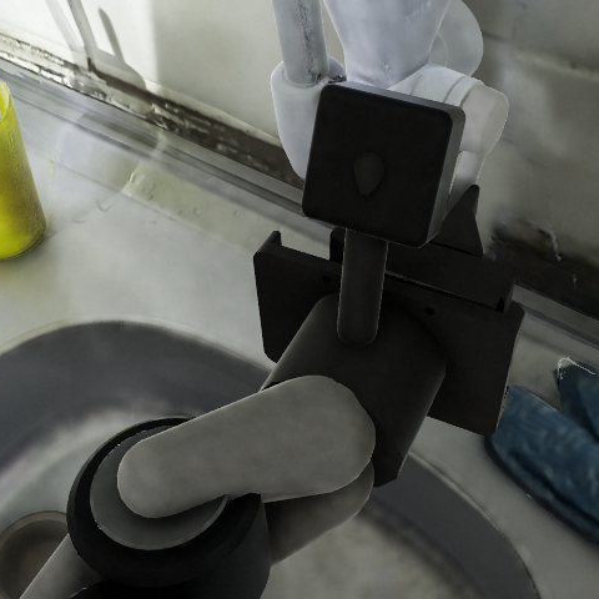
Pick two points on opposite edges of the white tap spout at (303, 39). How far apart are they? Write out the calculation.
Real span ≈ 1.7 cm
Opposite edges: (279, 43), (324, 37)
Apparent span = √((324 - 279)² + (43 - 37)²) = 45 px
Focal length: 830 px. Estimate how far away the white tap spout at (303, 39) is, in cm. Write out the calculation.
Depth = focal length × real span / apparent span = 830 × 1.7 / 45 = 31.4 cm
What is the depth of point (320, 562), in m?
0.538
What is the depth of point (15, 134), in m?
0.522
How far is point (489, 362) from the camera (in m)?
0.297
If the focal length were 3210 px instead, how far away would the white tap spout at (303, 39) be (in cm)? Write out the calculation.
Depth = focal length × real span / apparent span = 3210 × 1.7 / 45 = 121.3 cm
